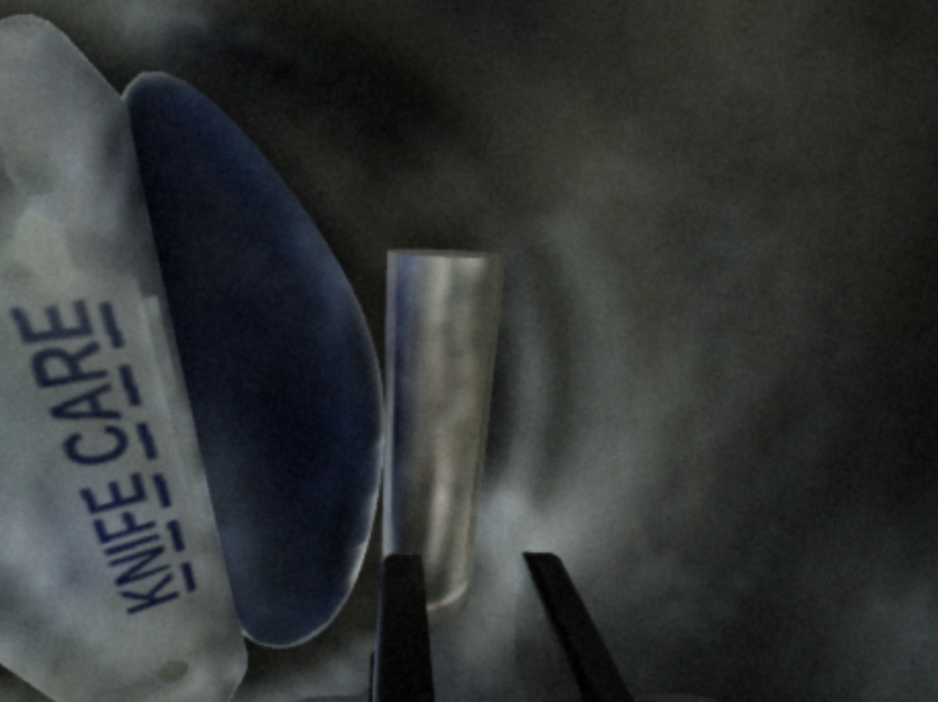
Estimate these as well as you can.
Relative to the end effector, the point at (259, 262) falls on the left.
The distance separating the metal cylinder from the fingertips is 0.024 m.
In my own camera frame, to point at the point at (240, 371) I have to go up.
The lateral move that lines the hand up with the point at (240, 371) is 0.038 m left.
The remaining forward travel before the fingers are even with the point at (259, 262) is 0.008 m.
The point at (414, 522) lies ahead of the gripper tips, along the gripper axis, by 0.020 m.
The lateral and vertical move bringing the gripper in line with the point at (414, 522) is 0.009 m left and 0.005 m up.
